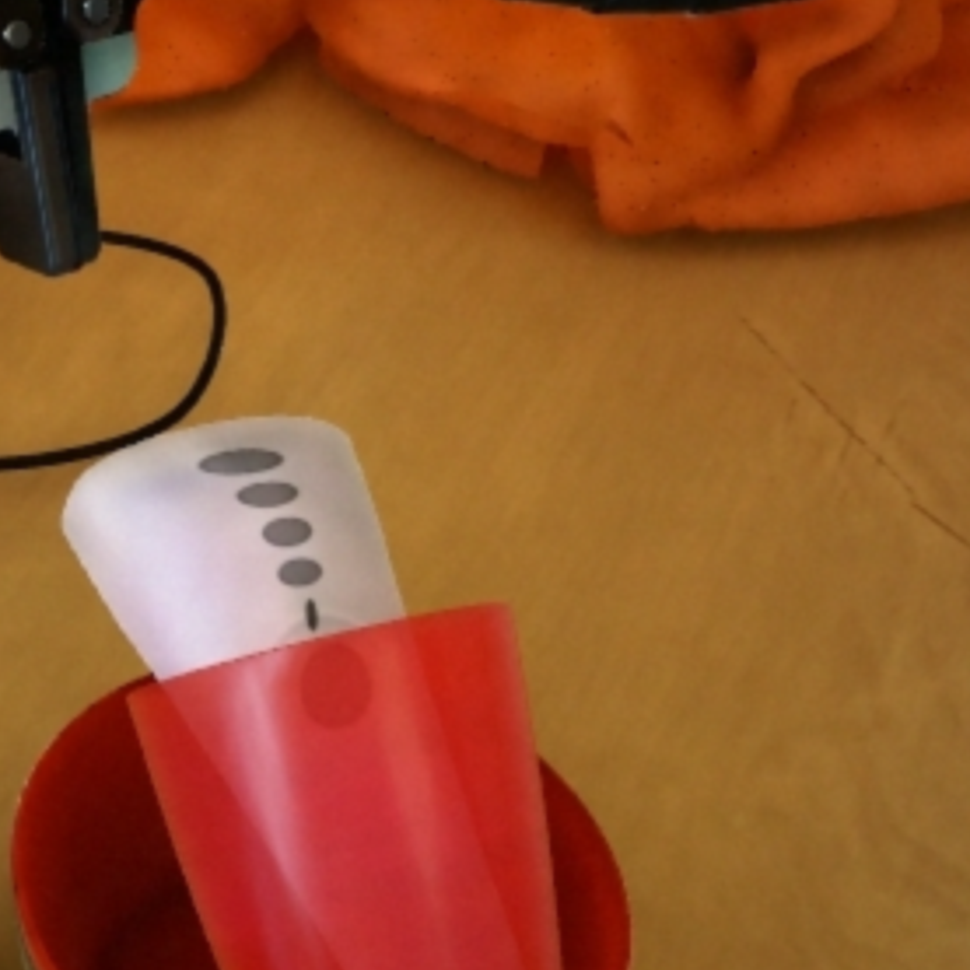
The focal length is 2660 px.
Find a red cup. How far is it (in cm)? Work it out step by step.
Location: (344, 961)
Opposite edges: (196, 911), (545, 824)
Size in pixels = sqrt((545 - 196)**2 + (911 - 824)**2) = 360 px
True size ~ 6.6 cm
Depth = focal length * true size / size in pixels = 2660 * 6.6 / 360 = 48.8 cm
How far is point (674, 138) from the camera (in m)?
0.771
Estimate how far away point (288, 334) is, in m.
0.718
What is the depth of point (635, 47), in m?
0.772
